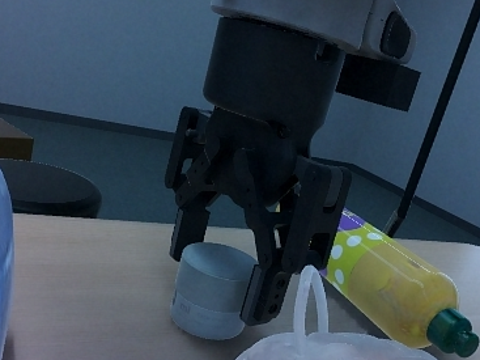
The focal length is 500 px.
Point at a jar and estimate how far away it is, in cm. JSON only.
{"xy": [198, 325], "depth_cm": 30.9}
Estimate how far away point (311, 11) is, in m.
0.241
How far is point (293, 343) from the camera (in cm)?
20.4
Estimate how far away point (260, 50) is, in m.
0.253
